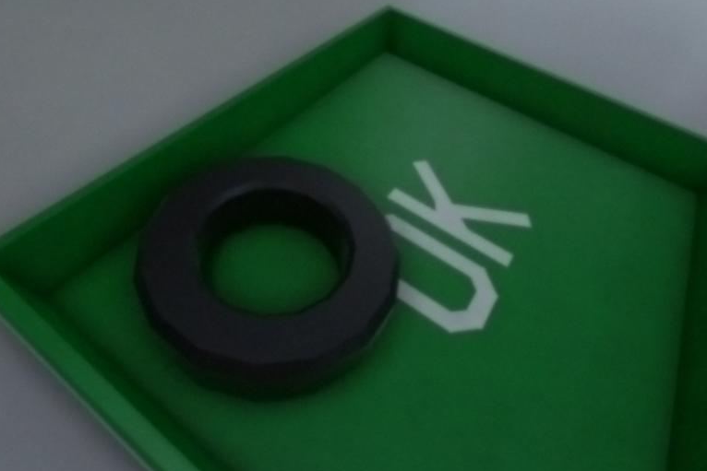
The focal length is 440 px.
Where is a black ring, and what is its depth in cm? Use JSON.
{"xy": [183, 298], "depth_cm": 6.2}
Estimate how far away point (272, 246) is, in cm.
8.4
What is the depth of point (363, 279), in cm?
6.8
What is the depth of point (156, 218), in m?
0.071
